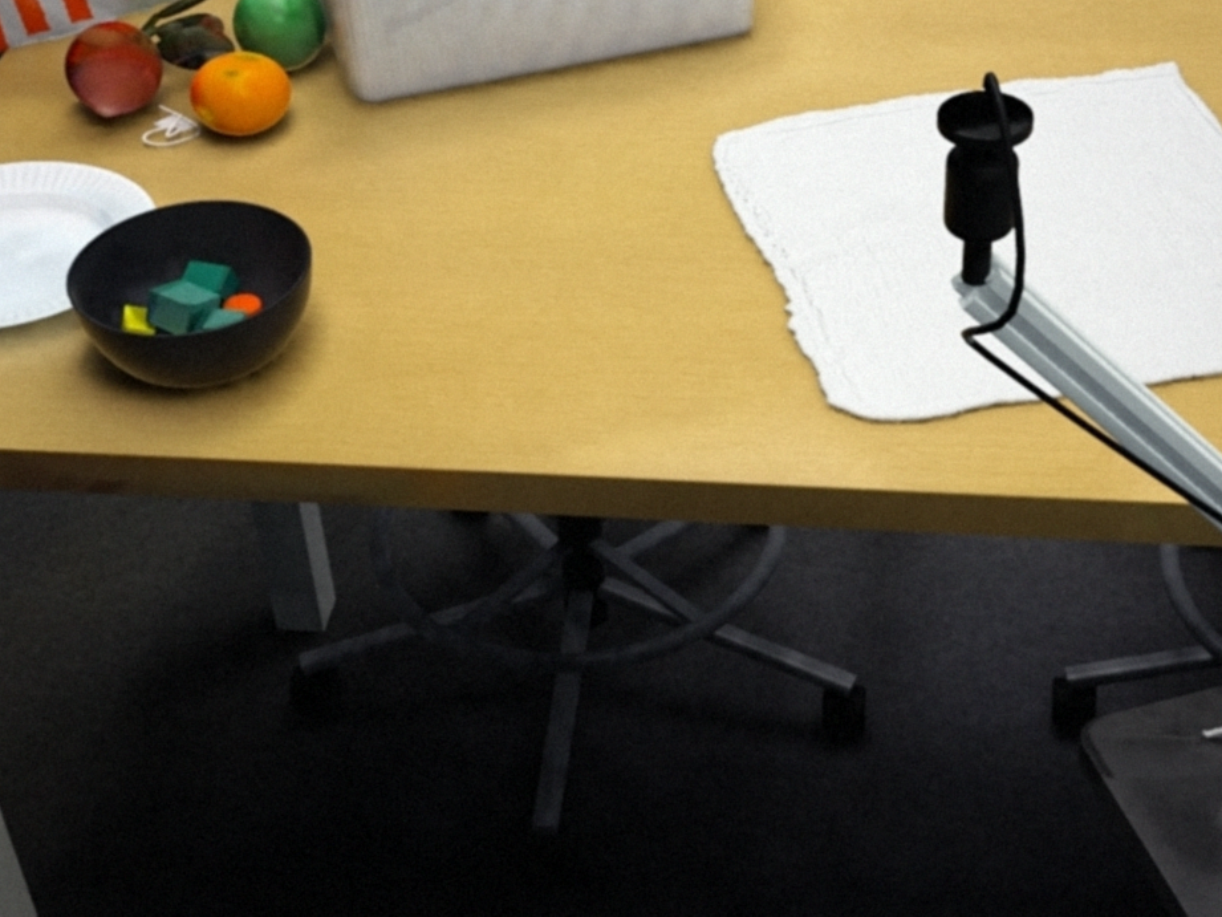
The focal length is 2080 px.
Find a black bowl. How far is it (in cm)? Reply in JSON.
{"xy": [230, 231], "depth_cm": 153.6}
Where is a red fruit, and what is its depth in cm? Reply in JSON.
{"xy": [94, 60], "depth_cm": 171.5}
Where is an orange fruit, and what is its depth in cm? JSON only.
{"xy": [248, 82], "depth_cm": 169.4}
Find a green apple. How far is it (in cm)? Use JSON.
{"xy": [272, 31], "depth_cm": 176.6}
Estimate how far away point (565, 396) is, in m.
1.445
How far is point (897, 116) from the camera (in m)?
1.731
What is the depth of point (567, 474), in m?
1.378
